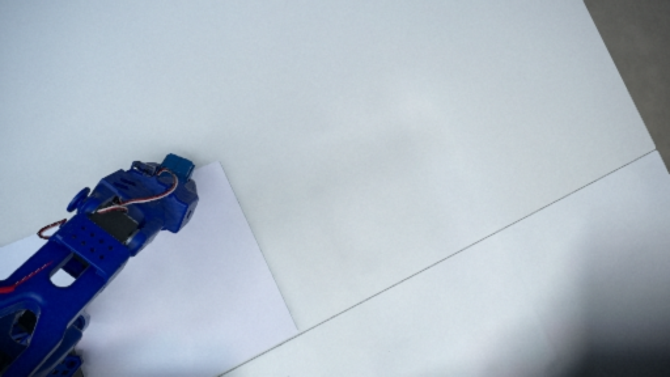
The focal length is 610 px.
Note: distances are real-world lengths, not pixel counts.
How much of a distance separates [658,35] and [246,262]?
5.372ft

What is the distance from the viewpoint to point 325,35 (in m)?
0.741

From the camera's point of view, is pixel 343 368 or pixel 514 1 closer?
pixel 343 368

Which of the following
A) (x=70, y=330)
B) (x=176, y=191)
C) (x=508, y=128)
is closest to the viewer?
(x=70, y=330)

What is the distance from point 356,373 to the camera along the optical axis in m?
0.682

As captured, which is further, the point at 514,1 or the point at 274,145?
the point at 514,1

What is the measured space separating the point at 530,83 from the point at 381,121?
0.710ft

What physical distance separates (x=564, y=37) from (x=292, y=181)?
0.427 meters

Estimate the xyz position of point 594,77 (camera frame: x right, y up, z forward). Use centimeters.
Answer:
(35.1, 15.0, 82.7)

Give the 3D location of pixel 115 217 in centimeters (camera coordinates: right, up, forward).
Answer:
(-17.0, -2.3, 47.6)

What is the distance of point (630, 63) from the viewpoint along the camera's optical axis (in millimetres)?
1764

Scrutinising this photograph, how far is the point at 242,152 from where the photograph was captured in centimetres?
69.2

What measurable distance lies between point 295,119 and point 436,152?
0.587 ft

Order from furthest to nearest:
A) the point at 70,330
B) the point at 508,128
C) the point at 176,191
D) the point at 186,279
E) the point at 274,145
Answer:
1. the point at 508,128
2. the point at 274,145
3. the point at 186,279
4. the point at 176,191
5. the point at 70,330

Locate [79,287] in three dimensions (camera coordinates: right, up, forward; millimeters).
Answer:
(-183, -71, 438)

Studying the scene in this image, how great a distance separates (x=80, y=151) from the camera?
0.650 meters

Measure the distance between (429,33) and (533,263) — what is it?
1.039 feet

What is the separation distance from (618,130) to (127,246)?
65.5 centimetres

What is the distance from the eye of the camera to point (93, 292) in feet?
1.450

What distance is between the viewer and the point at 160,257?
2.131 ft

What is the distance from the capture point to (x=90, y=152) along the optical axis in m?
0.653

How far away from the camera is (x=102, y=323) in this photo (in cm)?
62.5

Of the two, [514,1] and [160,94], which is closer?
[160,94]
